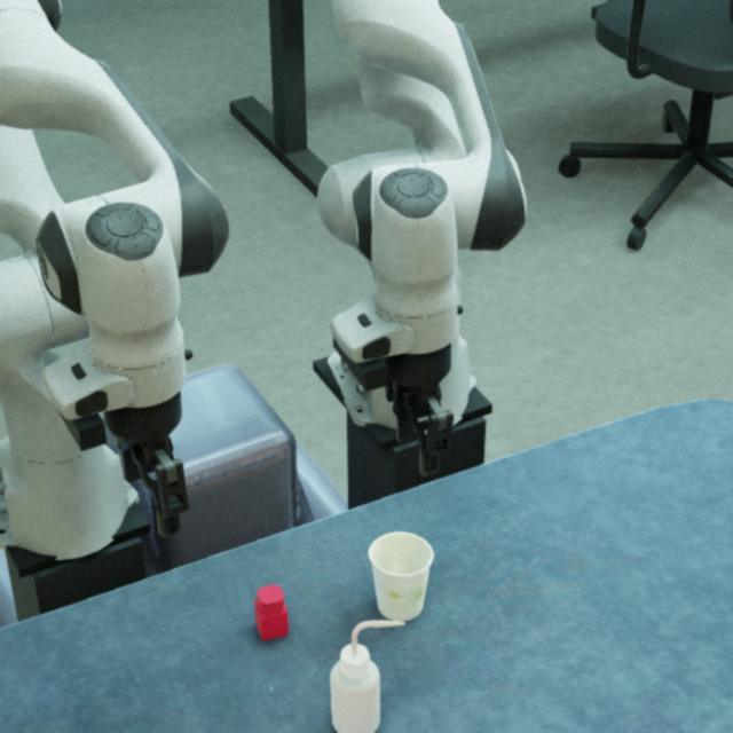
Q: What's the distance from my viewpoint to the white wash bottle at (359,708)?
A. 3.42 metres B. 1.79 metres
A: B
Q: Estimate the camera's range to the red block at (267,625).
A. 0.26 metres B. 0.99 metres C. 0.51 metres D. 1.93 metres
A: D
Q: Report the depth value at the white paper cup at (394,594).
A. 1.93 metres B. 3.83 metres
A: A
Q: Determine whether the point at (435,419) is positioned at a distance of less than 0.7 metres from the camera.
A. Yes B. No
A: B
Q: Please tell me the depth of the point at (49,300) as seen from the camera.
A. 1.84 metres B. 0.94 metres
A: A
Q: Of the two, the point at (341,335) and the point at (701,530), which is closest to the camera?
A. the point at (701,530) B. the point at (341,335)
A: B
Q: I need the actual distance from the white wash bottle at (359,708) to the white paper cup at (394,594), not the on-screen one.
A. 0.10 metres B. 0.03 metres C. 0.18 metres D. 0.05 metres
A: C
